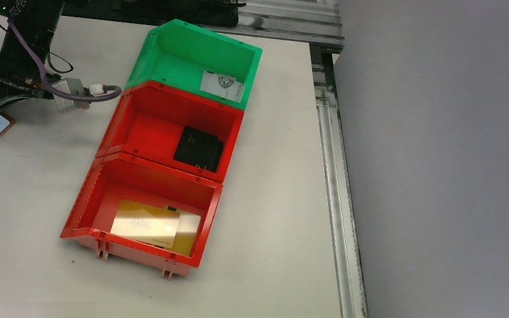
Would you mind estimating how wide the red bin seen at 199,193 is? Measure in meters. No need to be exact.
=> 0.13 m
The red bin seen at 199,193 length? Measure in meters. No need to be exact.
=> 0.18 m
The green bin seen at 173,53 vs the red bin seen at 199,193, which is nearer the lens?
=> the red bin
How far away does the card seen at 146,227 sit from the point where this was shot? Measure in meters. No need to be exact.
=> 0.78 m
